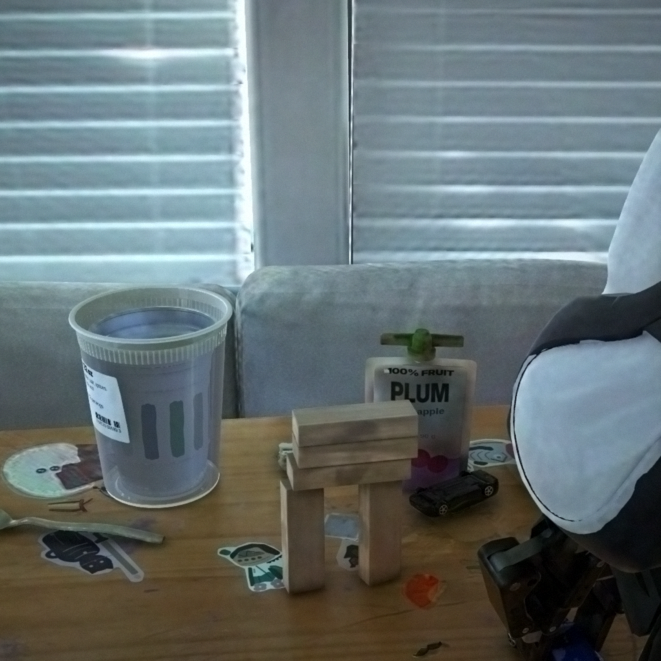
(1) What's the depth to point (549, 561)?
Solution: 62.6cm
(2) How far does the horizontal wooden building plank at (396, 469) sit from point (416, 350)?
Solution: 12.7cm
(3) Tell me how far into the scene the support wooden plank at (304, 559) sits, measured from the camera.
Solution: 77.2cm
